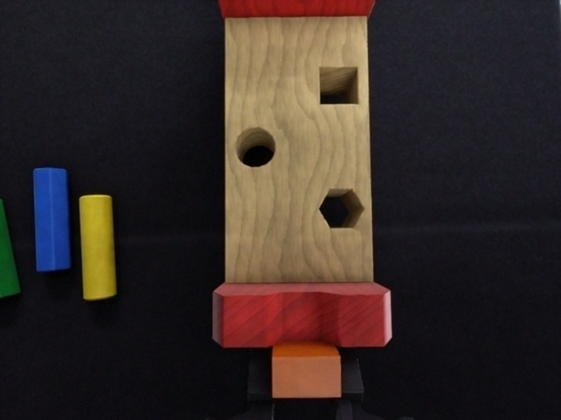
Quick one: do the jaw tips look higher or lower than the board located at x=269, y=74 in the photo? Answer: lower
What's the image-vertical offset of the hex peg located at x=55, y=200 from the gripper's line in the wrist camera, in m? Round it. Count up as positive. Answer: +0.03
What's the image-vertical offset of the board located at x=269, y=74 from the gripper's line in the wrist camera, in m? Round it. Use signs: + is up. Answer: +0.09
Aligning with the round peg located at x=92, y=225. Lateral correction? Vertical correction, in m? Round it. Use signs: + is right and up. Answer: (-0.10, +0.02)
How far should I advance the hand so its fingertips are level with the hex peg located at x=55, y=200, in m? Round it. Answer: 0.08
